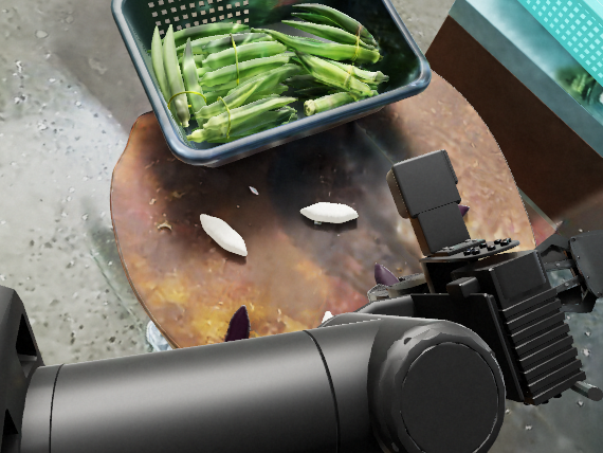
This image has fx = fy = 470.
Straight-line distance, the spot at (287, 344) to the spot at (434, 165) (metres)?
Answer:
0.196
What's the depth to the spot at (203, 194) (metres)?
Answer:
0.603
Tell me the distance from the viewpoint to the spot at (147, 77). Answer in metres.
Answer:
0.545
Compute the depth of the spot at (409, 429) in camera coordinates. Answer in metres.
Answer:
0.215
